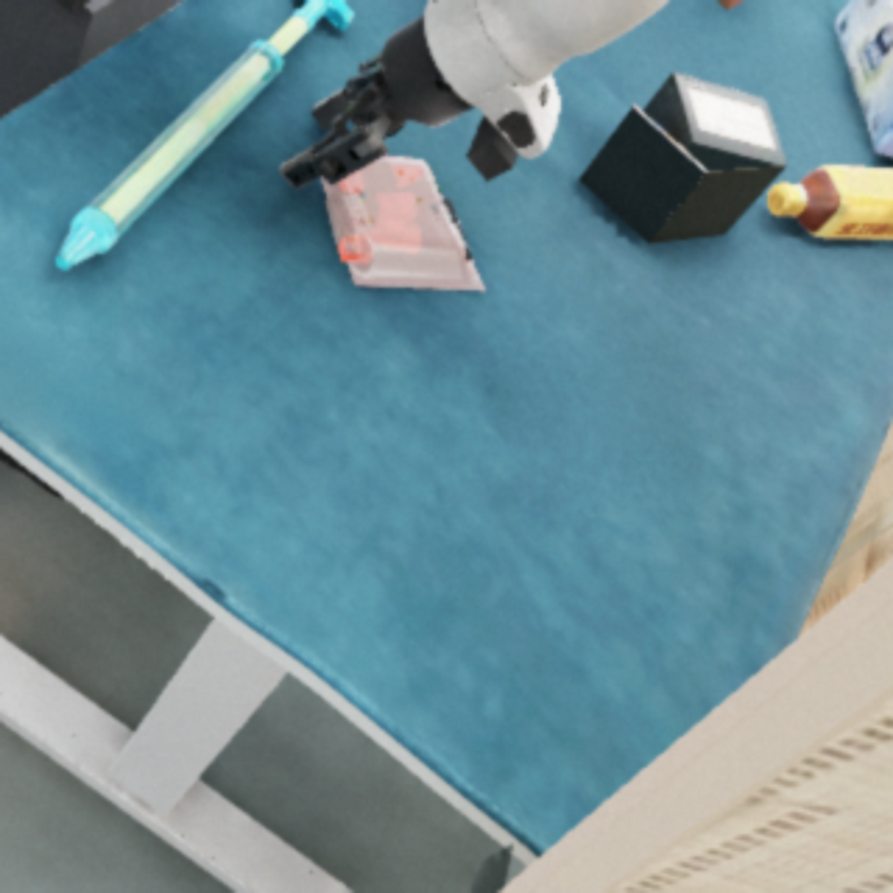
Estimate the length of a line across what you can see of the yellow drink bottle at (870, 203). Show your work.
Real size ≈ 6.6 cm
Opposite edges: (869, 237), (873, 168)
Apparent size = √((873 - 869)² + (237 - 168)²) = 69 px
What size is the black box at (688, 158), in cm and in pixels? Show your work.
Real size ≈ 16.3 cm
Opposite edges: (628, 225), (747, 95)
Apparent size = √((747 - 628)² + (225 - 95)²) = 176 px
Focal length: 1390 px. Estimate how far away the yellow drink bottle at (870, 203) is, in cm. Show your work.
Depth = focal length · real size / apparent size = 1390 · 6.6 / 69 = 133.0 cm
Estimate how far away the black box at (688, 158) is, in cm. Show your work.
Depth = focal length · real size / apparent size = 1390 · 16.3 / 176 = 128.7 cm
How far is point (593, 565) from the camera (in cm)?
101.8
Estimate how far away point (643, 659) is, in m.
0.991
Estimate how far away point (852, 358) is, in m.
1.281
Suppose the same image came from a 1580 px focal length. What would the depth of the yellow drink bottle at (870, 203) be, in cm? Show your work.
Depth = focal length · real size / apparent size = 1580 · 6.6 / 69 = 151.1 cm
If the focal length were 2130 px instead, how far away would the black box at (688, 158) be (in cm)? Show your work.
Depth = focal length · real size / apparent size = 2130 · 16.3 / 176 = 197.3 cm
